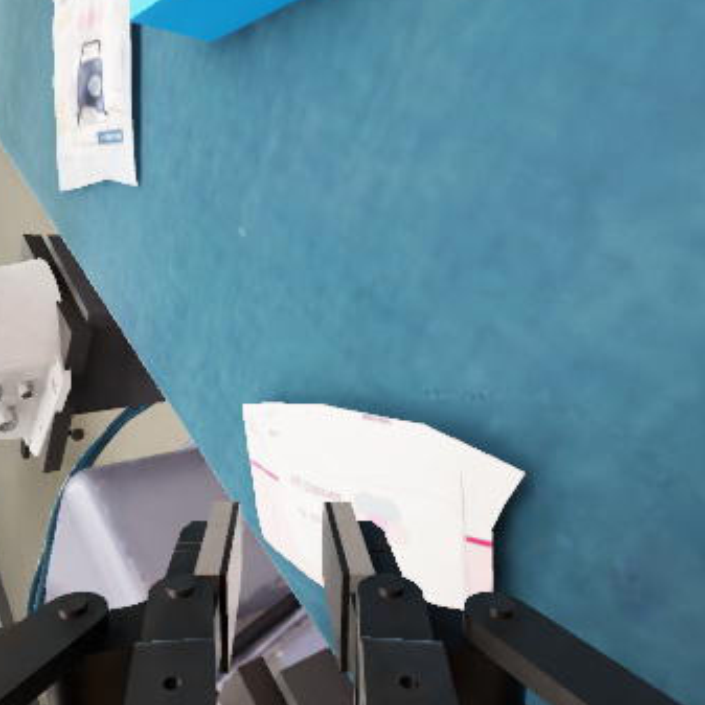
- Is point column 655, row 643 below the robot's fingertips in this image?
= Yes.
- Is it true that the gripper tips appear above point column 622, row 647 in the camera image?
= Yes.
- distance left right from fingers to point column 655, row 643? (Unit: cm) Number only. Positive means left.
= -12.4
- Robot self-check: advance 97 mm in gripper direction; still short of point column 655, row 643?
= No.
